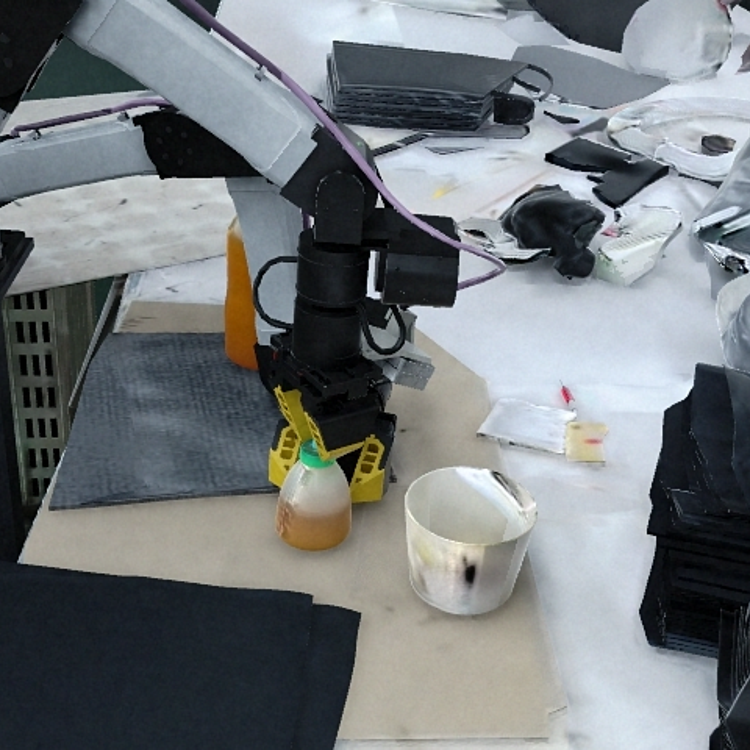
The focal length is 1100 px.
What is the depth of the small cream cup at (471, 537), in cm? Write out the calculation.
Actual size ≈ 13.1 cm
Edges: (471, 467), (471, 615)
Size in pixels = 615 - 467 = 148 px
Distance = focal length · actual size / size in pixels = 1100 · 13.1 / 148 = 97.4 cm
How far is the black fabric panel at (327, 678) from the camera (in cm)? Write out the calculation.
Actual size ≈ 3.6 cm
Edges: (303, 675), (349, 682)
Size in pixels = √((349 - 303)² + (682 - 675)²) = 47 px
Distance = focal length · actual size / size in pixels = 1100 · 3.6 / 47 = 84.3 cm
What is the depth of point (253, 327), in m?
1.207
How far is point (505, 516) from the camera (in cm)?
98.1
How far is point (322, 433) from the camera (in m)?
0.901
